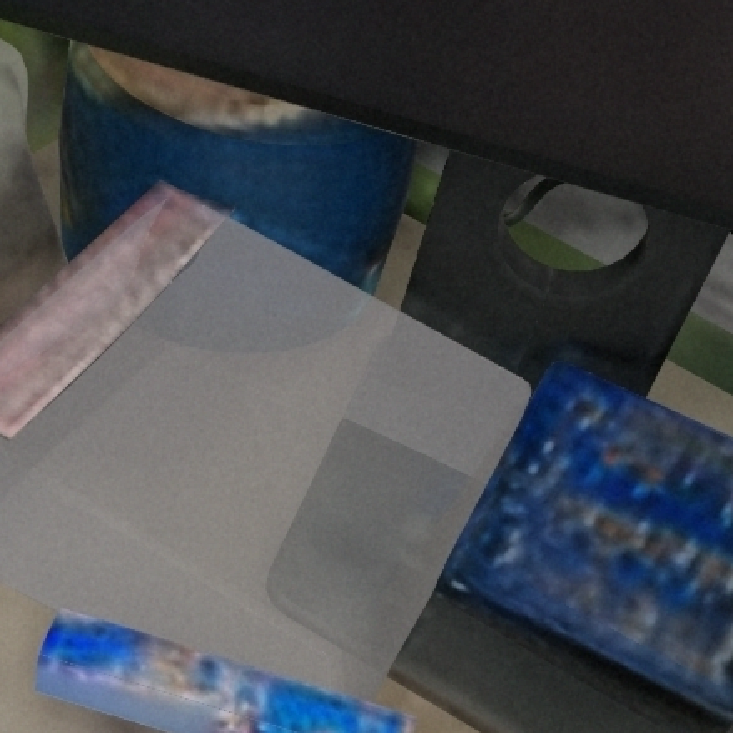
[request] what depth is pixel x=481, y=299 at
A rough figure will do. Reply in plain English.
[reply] It's roughly 47 cm from the lens.
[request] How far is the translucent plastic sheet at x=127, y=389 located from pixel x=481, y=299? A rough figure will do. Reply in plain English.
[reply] roughly 14 cm
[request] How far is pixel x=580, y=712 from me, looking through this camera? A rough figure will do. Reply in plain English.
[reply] Maybe 41 cm.
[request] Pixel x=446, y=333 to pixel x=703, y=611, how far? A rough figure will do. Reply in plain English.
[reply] Around 14 cm.
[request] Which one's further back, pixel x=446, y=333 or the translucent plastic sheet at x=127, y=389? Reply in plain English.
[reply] That's pixel x=446, y=333.
